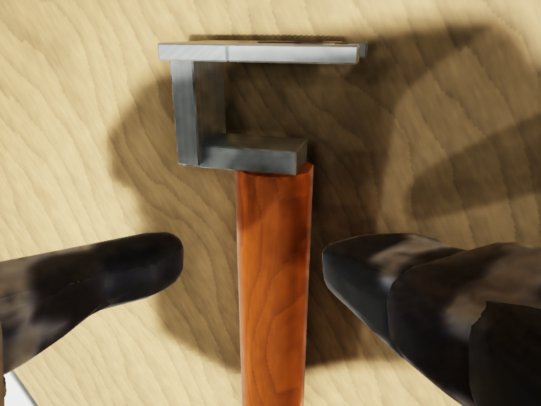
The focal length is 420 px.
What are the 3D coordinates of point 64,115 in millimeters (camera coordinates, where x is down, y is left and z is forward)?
(-24, 56, 115)

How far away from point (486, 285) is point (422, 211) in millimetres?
46

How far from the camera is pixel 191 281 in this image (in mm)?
122

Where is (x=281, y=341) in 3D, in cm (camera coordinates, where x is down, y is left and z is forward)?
(3.3, -0.3, 10.0)

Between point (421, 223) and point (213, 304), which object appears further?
point (213, 304)

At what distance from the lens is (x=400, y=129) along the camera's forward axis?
9.3 centimetres

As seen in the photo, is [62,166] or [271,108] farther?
[62,166]

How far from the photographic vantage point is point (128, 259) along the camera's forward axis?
2.98 inches

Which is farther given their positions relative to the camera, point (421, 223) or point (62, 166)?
point (62, 166)

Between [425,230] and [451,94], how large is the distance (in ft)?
0.102

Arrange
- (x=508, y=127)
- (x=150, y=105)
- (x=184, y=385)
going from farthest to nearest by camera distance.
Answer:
(x=184, y=385), (x=150, y=105), (x=508, y=127)

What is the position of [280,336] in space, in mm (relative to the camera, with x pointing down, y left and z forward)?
(31, -2, 99)

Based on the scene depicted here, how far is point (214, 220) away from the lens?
0.114 meters

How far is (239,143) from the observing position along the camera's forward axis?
3.53 inches

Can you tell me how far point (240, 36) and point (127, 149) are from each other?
43 millimetres

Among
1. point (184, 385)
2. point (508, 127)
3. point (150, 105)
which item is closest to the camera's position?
point (508, 127)

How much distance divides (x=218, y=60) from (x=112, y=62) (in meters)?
0.045

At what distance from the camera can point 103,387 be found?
0.147 meters

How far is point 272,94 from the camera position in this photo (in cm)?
9.8

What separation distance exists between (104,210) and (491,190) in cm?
10.1

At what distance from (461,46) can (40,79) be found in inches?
4.09

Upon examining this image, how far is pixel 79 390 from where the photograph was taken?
151mm

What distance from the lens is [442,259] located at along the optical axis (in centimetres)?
6.5
